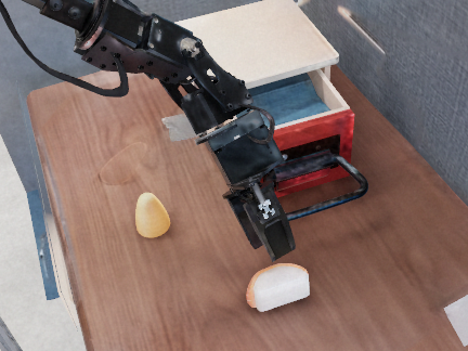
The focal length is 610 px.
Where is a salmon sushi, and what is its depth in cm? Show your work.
Location: (265, 285)
Edge pixels: (245, 296), (308, 274)
Size in pixels = √((308 − 245)² + (296 − 274)²) = 67 px
True size ≈ 5.7 cm
Depth = focal length × true size ÷ size in pixels = 610 × 5.7 ÷ 67 = 51.9 cm
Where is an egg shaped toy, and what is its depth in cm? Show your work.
Location: (146, 206)
Edge pixels: (135, 215), (167, 215)
Size in pixels = 167 − 135 = 32 px
True size ≈ 3.2 cm
Depth = focal length × true size ÷ size in pixels = 610 × 3.2 ÷ 32 = 61.0 cm
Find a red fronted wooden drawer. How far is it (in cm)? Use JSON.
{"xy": [308, 143], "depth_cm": 59.1}
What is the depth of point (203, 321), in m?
0.54
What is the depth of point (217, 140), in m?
0.48
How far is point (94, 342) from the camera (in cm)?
53.7
